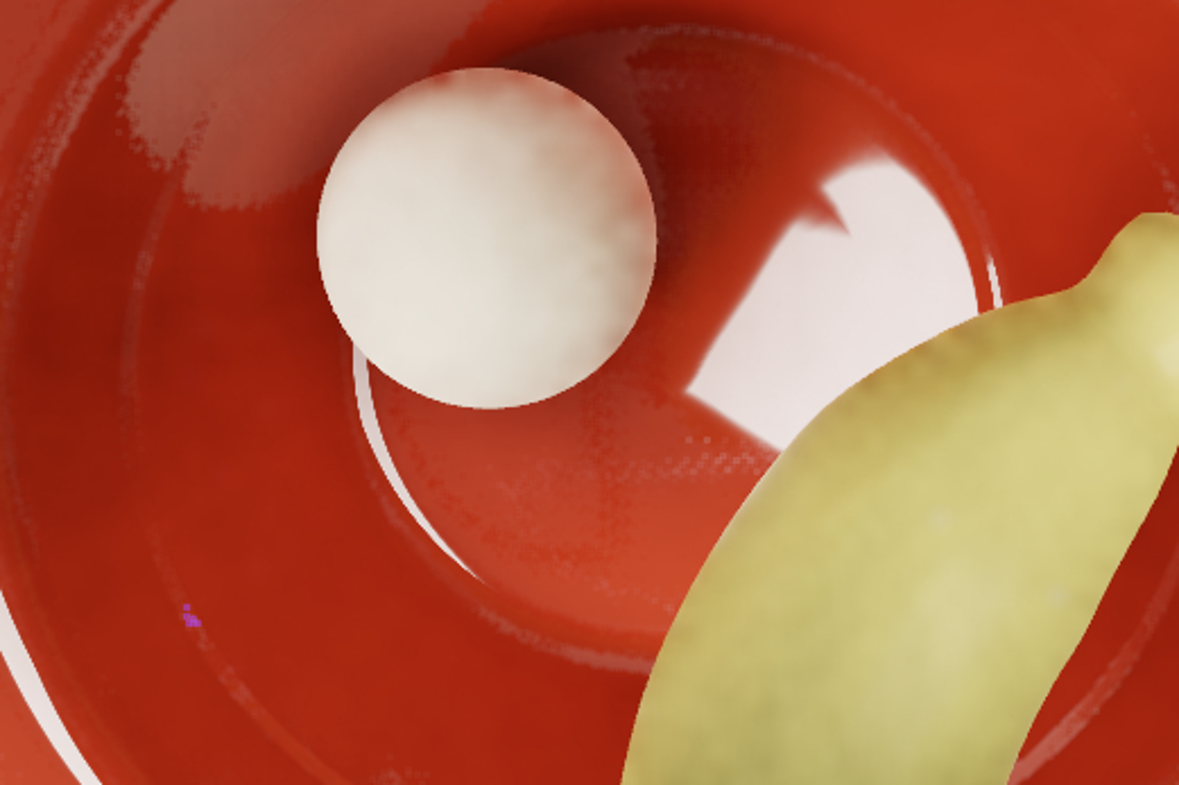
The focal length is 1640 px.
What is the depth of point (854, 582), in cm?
12.1
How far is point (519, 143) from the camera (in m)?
0.176
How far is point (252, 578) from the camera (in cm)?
21.0
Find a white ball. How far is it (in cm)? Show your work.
Pixel: (471, 200)
Edges: (317, 237), (656, 237)
Size in pixels = 656 − 317 = 339 px
Real size ≈ 3.8 cm
Depth = focal length × real size ÷ size in pixels = 1640 × 3.8 ÷ 339 = 18.4 cm
